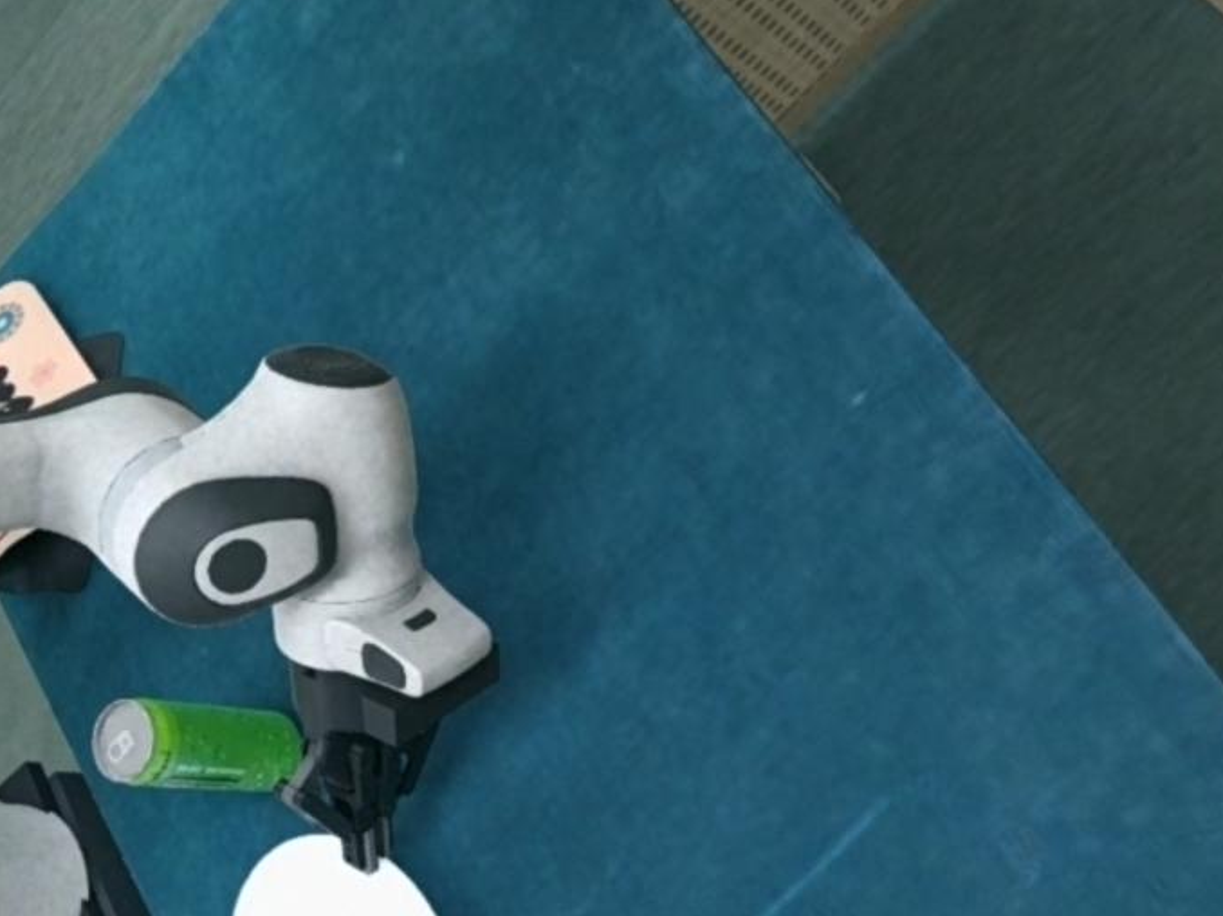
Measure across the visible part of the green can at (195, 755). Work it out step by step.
True size: about 5.6 cm
Opposite edges: (194, 787), (199, 703)
Apparent size = sqrt((199 - 194)^2 + (787 - 703)^2) = 84 px
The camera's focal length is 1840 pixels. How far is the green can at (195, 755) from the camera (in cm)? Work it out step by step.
Distance from the camera = focal length * true size / apparent size = 1840 * 5.6 / 84 = 122.7 cm
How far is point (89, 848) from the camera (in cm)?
139.5
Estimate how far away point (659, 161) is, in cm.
119.9
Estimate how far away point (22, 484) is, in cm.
101.2
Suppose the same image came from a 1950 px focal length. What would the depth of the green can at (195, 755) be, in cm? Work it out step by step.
Distance from the camera = focal length * true size / apparent size = 1950 * 5.6 / 84 = 130.0 cm
